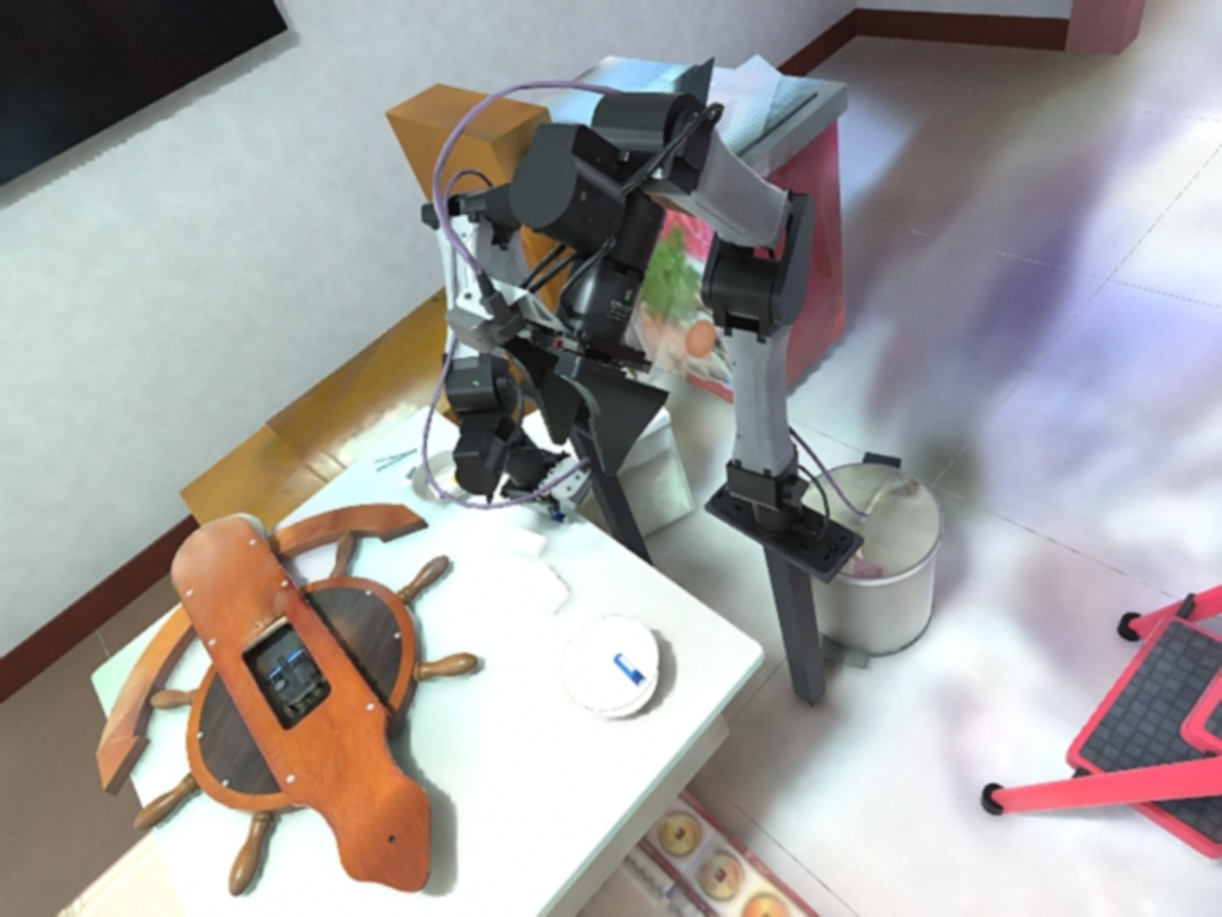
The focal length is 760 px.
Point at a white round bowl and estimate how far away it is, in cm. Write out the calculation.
Pixel: (613, 691)
Opposite edges: (609, 616), (609, 716)
Apparent span = 716 - 616 = 100 px
Real span ≈ 12.2 cm
Depth = focal length × real span / apparent span = 760 × 12.2 / 100 = 92.7 cm
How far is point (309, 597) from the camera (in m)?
1.142
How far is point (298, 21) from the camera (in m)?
1.799
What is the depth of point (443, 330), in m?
1.930
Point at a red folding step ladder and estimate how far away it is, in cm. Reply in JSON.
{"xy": [1171, 747], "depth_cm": 104.8}
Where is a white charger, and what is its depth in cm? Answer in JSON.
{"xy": [543, 578], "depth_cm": 105.4}
